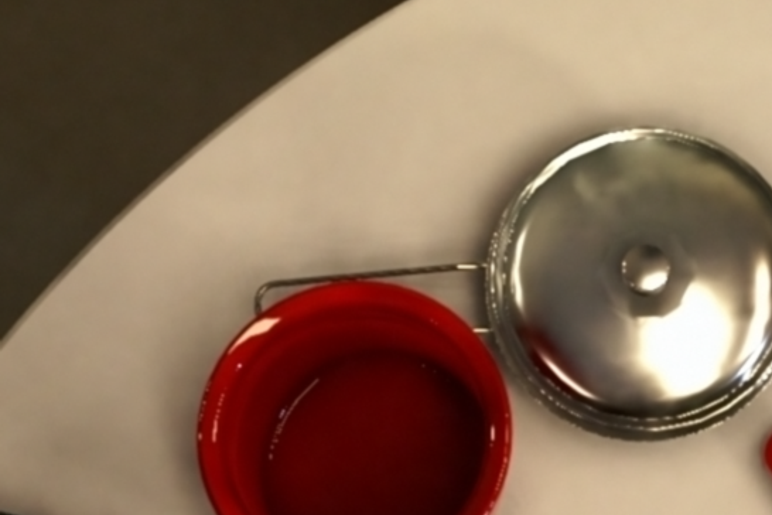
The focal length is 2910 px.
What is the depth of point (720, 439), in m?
0.92
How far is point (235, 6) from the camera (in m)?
1.72
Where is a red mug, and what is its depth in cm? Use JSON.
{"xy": [361, 409], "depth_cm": 92.0}
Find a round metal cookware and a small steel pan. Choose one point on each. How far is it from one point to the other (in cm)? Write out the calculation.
Round metal cookware: at (603, 326), depth ≈ 89.1 cm
Small steel pan: at (692, 432), depth ≈ 89.0 cm
Gap in the image plane ≈ 4.2 cm
Depth gap = 89.1 − 89.0 = 0.1 cm
Total distance = √(gap in the image plane² + depth gap²) = √(4.2² + 0.1²) = 4.2 cm
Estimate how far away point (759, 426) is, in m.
0.92
